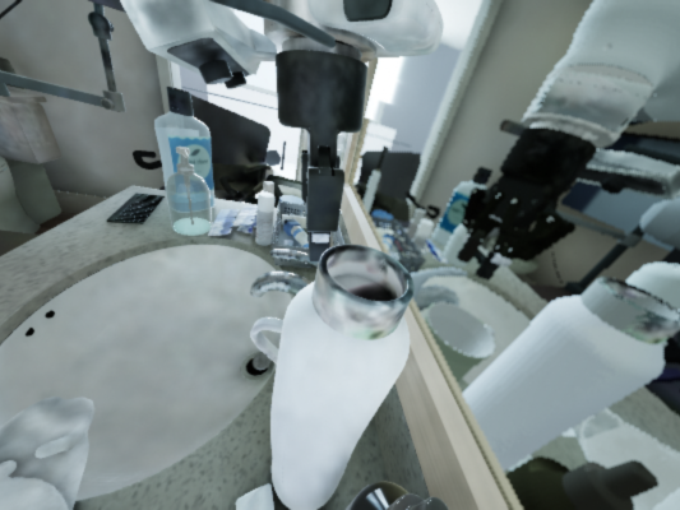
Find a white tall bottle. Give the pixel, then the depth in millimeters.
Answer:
(341, 324), 103 millimeters

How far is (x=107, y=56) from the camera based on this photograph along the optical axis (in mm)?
549

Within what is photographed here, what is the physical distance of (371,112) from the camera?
50.8cm

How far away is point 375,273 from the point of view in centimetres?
13.7

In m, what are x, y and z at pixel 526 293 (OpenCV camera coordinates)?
(0.116, 0.024, 0.139)

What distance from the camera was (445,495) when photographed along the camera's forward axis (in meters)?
0.165

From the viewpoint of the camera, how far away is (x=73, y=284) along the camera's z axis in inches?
15.67

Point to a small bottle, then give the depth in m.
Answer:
(264,237), 0.550 m

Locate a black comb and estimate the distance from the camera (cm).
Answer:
[144, 205], 59.6 cm

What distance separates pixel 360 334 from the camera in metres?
0.103

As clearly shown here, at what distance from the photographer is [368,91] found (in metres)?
0.534

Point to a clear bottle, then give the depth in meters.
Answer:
(198, 221), 0.523 meters

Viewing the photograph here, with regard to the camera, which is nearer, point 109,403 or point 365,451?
point 365,451

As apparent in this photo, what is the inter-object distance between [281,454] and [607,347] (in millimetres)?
199

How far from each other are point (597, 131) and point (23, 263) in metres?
0.677

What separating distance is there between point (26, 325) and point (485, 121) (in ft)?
1.948

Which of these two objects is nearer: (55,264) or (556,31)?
(556,31)

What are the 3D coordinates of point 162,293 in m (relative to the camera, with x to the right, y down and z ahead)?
(-0.370, 0.083, 0.522)

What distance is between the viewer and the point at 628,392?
0.093 metres

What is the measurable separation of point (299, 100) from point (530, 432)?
26.2 cm

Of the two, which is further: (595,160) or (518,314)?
(518,314)
